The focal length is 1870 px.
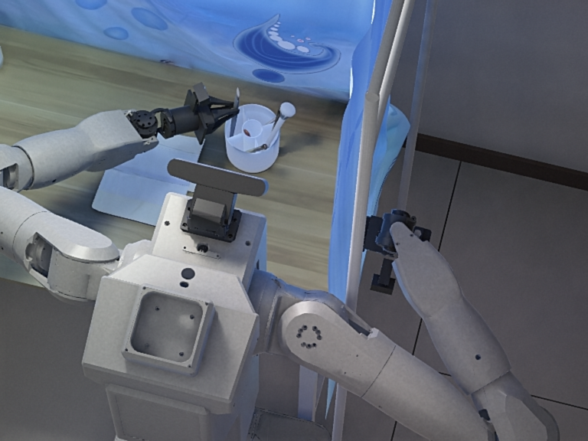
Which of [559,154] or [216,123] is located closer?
[216,123]

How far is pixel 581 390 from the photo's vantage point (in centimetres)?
472.2

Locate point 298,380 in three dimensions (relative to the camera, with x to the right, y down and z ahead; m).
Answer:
(0.011, 0.404, 4.726)

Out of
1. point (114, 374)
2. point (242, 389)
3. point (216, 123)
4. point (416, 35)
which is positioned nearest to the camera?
point (114, 374)

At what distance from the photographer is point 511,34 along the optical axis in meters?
4.363

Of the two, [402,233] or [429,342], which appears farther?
[429,342]

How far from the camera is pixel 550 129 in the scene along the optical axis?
4729 millimetres

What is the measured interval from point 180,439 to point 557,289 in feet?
5.793

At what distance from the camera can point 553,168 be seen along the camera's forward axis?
16.040ft

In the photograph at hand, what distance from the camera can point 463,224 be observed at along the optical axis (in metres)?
4.908

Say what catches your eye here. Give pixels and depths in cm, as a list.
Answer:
- large white handled brush (288, 111): 400.2 cm

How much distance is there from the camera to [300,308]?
3.284 m

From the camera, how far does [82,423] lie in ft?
15.330

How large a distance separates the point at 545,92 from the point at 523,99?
79 mm

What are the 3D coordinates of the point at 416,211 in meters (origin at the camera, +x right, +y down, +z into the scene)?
(0.322, -0.023, 4.922)

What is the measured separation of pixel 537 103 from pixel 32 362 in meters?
1.429

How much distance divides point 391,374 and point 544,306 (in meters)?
1.605

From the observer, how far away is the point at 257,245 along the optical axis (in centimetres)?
327.8
